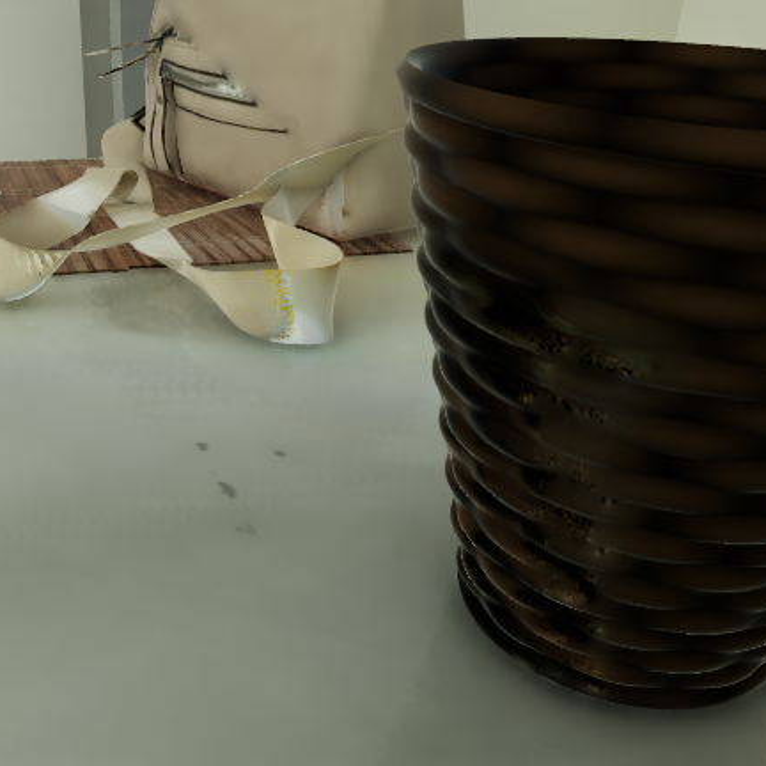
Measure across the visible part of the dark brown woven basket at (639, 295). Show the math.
Real span ≈ 22.5 cm
Edge pixels: (690, 42), (690, 708)
Span in pixels = 708 − 42 = 666 px
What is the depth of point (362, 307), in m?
0.60
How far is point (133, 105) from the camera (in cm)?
228.0
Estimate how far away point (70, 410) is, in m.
0.46
